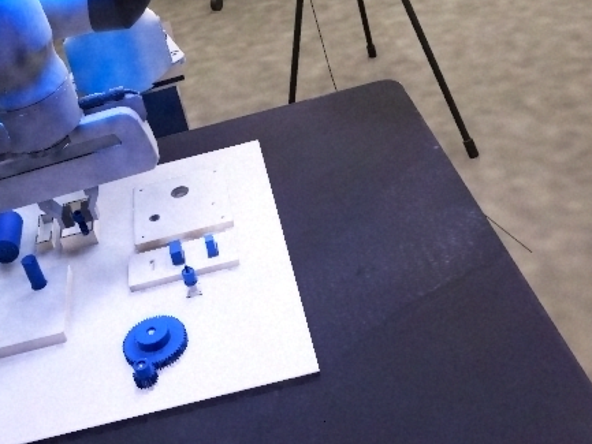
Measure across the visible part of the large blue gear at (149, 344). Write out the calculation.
Real size ≈ 6.2 cm
Edge pixels: (123, 353), (187, 332)
Size in pixels = sqrt((187 - 123)^2 + (353 - 332)^2) = 67 px
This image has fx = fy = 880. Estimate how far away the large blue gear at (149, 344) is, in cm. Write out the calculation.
Distance from the camera = focal length * real size / size in pixels = 880 * 6.2 / 67 = 81.4 cm
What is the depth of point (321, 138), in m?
1.07
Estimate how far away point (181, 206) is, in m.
0.99
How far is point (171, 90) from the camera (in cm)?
128.5
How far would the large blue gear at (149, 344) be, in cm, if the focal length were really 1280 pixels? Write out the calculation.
Distance from the camera = focal length * real size / size in pixels = 1280 * 6.2 / 67 = 118.4 cm
